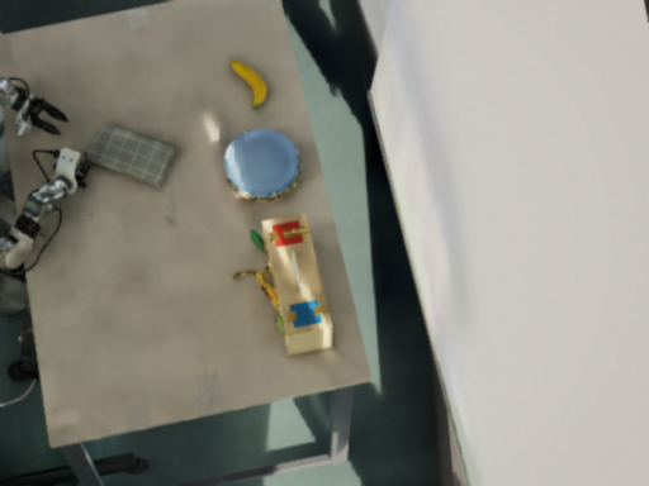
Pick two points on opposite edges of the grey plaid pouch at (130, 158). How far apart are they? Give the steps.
Actual size: about 21.4 cm
Edges: (91, 145), (166, 171)
Apparent size = sqrt((166 - 91)^2 + (171 - 145)^2) = 79 px
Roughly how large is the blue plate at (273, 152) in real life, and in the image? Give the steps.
Actual size: about 19.0 cm
Edges: (224, 162), (298, 162)
Apparent size = 298 - 224 = 74 px
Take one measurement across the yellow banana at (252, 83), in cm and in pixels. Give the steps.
Actual size: about 12.3 cm
Edges: (242, 63), (262, 102)
Apparent size = sqrt((262 - 242)^2 + (102 - 63)^2) = 44 px
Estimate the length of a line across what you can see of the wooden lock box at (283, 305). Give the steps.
Actual size: about 33.7 cm
Edges: (263, 220), (295, 354)
Apparent size = sqrt((295 - 263)^2 + (354 - 220)^2) = 138 px
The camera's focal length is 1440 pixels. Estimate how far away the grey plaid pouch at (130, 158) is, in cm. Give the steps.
Depth = focal length * actual size / apparent size = 1440 * 21.4 / 79 = 390.1 cm
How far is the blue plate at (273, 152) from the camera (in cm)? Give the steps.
Depth = focal length * actual size / apparent size = 1440 * 19.0 / 74 = 369.7 cm
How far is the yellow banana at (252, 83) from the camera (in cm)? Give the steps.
Depth = focal length * actual size / apparent size = 1440 * 12.3 / 44 = 402.5 cm
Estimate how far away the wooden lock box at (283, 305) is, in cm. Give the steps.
Depth = focal length * actual size / apparent size = 1440 * 33.7 / 138 = 351.7 cm
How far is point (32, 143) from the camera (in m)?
3.768
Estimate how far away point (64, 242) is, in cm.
365.2
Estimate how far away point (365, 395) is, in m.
4.299
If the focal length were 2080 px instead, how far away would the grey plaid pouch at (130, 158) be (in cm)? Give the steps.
Depth = focal length * actual size / apparent size = 2080 * 21.4 / 79 = 563.4 cm
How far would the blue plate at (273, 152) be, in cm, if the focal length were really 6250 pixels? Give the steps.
Depth = focal length * actual size / apparent size = 6250 * 19.0 / 74 = 1604.7 cm
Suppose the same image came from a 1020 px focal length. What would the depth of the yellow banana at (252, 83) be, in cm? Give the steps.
Depth = focal length * actual size / apparent size = 1020 * 12.3 / 44 = 285.1 cm
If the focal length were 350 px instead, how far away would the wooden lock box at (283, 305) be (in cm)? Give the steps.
Depth = focal length * actual size / apparent size = 350 * 33.7 / 138 = 85.5 cm
